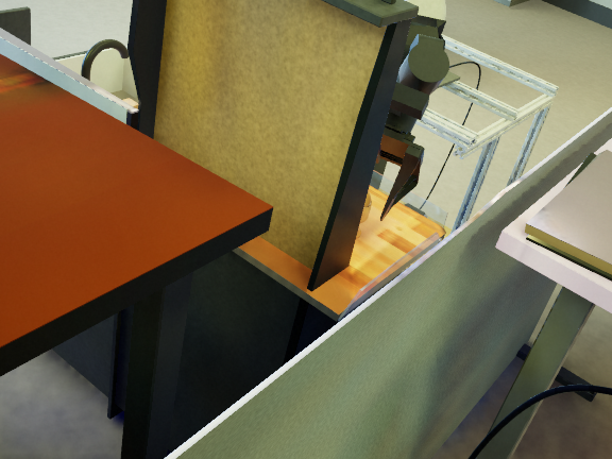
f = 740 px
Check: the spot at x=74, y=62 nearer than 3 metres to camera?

yes

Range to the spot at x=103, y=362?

1.33 metres

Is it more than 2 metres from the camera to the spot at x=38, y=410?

no

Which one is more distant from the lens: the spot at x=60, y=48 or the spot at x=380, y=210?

the spot at x=60, y=48

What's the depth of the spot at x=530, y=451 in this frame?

1.51 metres

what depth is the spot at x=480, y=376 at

1.44 metres

